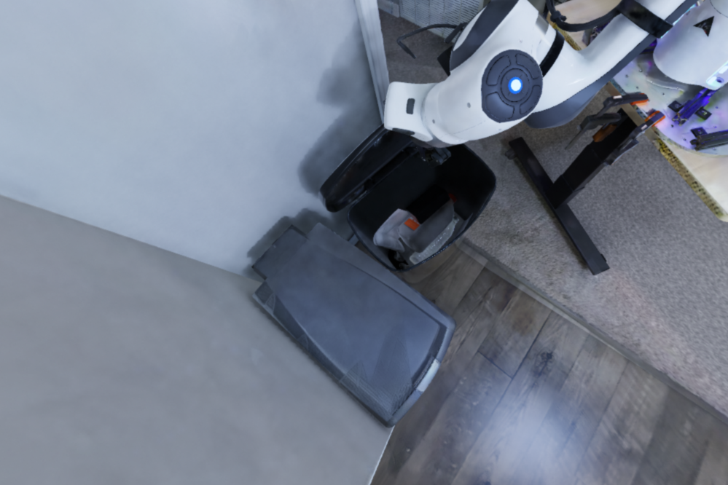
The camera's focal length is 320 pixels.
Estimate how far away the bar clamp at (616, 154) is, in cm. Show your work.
True span ≈ 24.0 cm
Edges: (588, 182), (661, 112)
Span in pixels = √((661 − 588)² + (182 − 112)²) = 101 px
Distance from the camera = focal length × true span ÷ span in pixels = 320 × 24.0 ÷ 101 = 76.0 cm
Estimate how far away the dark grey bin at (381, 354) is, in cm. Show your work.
True span ≈ 47.1 cm
Edges: (276, 240), (429, 382)
Span in pixels = √((429 − 276)² + (382 − 240)²) = 209 px
Distance from the camera = focal length × true span ÷ span in pixels = 320 × 47.1 ÷ 209 = 72.1 cm
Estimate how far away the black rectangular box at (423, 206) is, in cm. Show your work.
True span ≈ 15.3 cm
Edges: (411, 217), (444, 189)
Span in pixels = √((444 − 411)² + (217 − 189)²) = 43 px
Distance from the camera = focal length × true span ÷ span in pixels = 320 × 15.3 ÷ 43 = 113.9 cm
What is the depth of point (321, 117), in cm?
76.8
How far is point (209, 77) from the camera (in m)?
0.500
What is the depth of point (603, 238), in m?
1.372
